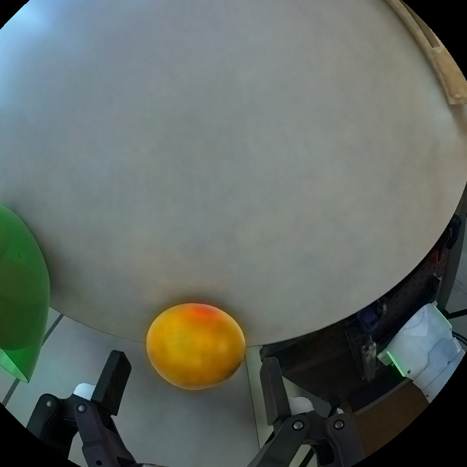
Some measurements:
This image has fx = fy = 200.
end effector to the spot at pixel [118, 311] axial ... 3.3 centimetres
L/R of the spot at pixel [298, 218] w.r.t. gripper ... right
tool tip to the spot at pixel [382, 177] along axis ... 3.7 centimetres
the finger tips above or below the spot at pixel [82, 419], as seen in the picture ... above
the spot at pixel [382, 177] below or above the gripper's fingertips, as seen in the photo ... above
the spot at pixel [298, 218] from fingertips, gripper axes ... 6.3 centimetres right / 7.4 centimetres up / 3.5 centimetres forward
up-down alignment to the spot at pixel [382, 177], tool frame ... 10.4 centimetres up
